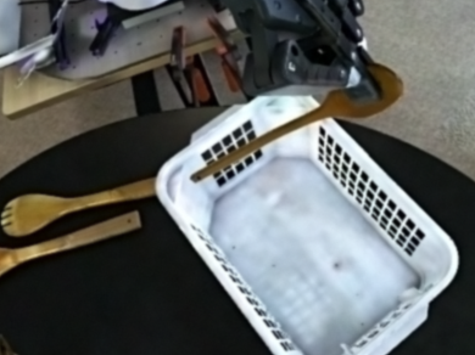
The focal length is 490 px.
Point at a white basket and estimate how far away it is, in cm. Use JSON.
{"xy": [311, 286], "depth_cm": 53.2}
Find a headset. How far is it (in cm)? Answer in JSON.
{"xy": [3, 50], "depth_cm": 77.8}
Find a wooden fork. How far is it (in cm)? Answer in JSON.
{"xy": [22, 221], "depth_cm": 61.1}
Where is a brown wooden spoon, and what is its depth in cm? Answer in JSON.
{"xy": [331, 110], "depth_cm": 33.3}
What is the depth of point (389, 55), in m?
1.602
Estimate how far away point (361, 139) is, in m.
0.618
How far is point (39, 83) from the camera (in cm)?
79.4
